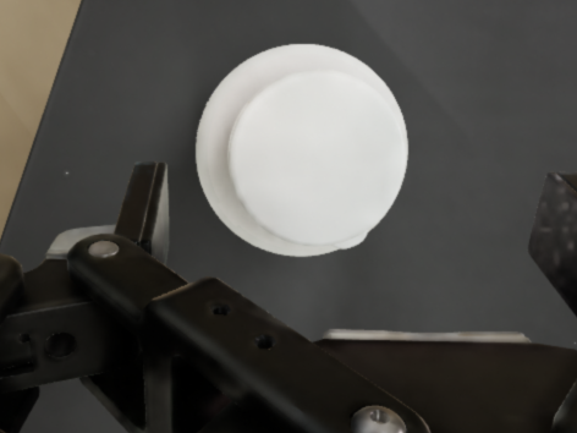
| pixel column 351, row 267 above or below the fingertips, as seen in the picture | below |
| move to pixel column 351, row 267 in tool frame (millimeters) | 17 to the right / 65 down / 66 forward |
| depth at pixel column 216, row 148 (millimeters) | 176 |
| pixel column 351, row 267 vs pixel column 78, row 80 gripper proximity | pixel column 351, row 267 |
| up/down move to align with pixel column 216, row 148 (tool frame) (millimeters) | 7 up |
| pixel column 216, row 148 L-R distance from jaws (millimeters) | 31 to the left |
